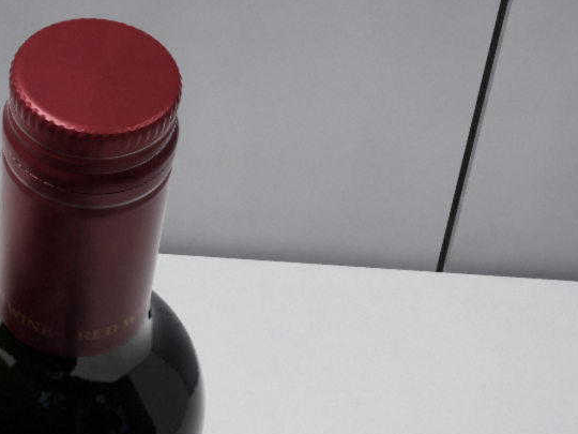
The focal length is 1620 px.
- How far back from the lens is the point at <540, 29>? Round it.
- approx. 59 cm
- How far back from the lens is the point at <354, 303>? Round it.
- approx. 65 cm
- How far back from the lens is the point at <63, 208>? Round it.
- approx. 27 cm
